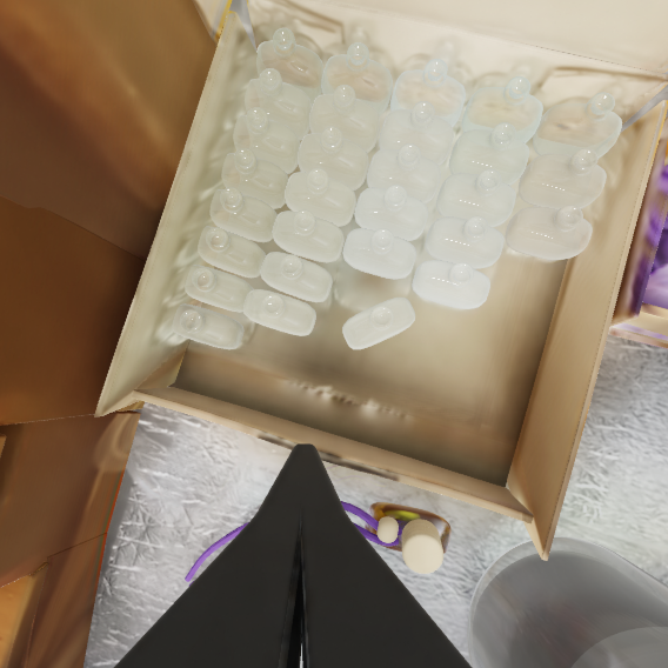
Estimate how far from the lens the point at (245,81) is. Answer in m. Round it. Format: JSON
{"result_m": 0.24}
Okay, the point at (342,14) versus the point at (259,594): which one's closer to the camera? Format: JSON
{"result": "point at (259,594)"}
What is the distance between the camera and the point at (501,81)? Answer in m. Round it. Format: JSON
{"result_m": 0.24}
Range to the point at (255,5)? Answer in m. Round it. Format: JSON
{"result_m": 0.23}
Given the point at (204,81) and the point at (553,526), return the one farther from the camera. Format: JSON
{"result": "point at (204,81)"}
